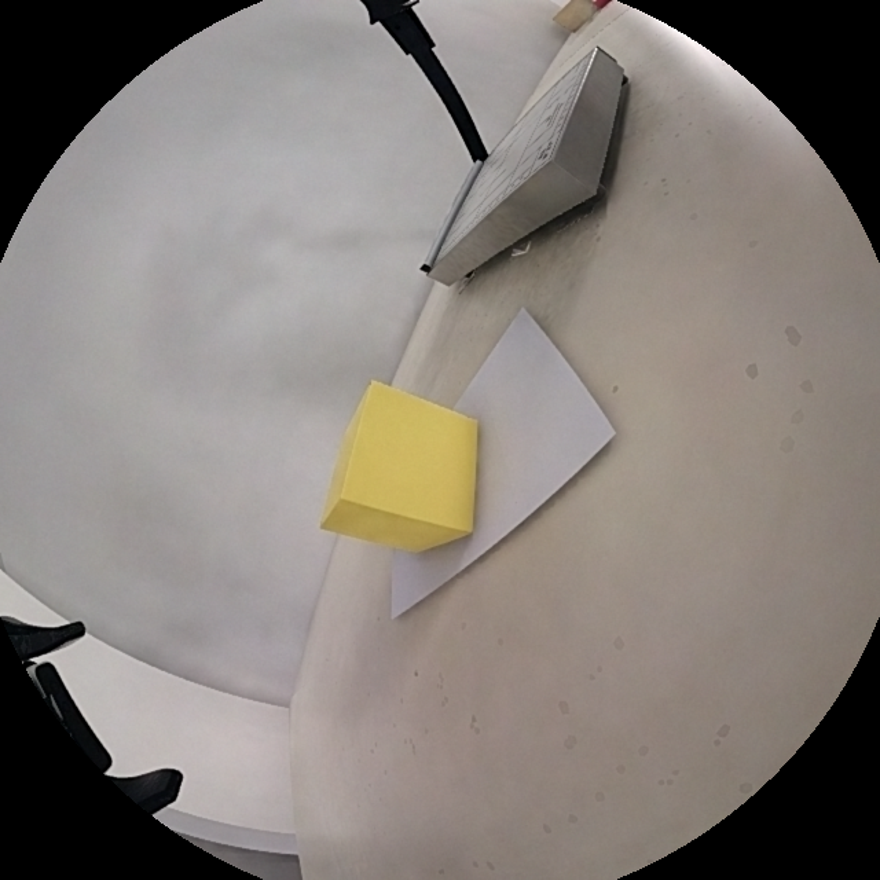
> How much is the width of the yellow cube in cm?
7 centimeters
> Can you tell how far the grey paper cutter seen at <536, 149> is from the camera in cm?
13 centimeters
